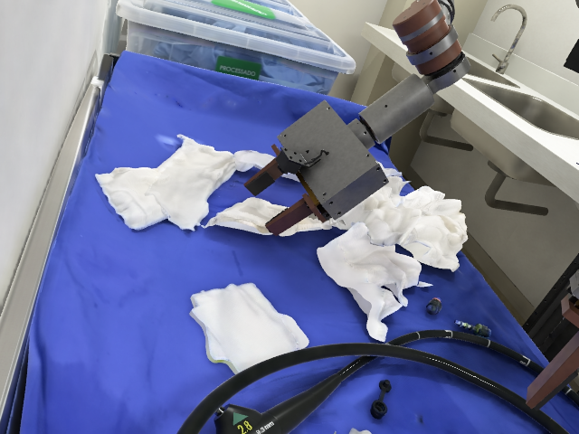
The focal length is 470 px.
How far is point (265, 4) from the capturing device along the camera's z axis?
4.605ft

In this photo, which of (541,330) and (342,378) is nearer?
(342,378)

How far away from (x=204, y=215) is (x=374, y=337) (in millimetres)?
269

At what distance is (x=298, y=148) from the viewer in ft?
2.016

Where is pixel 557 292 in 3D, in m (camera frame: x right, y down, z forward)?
(0.625, 0.176, 1.093)

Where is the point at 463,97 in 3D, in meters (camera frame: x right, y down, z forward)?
(0.641, -0.441, 1.726)

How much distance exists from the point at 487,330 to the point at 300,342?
25.2cm

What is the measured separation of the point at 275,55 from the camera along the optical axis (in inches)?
41.09

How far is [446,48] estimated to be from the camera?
0.547 metres

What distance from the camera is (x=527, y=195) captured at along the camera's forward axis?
7.329 feet

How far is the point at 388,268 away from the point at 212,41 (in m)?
0.648

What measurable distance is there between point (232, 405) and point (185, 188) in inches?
14.46

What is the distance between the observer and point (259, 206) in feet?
2.179

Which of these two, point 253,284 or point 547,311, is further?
point 547,311

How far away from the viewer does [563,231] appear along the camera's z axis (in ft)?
6.676

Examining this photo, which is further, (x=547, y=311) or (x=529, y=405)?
(x=547, y=311)

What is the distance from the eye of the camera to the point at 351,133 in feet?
1.919
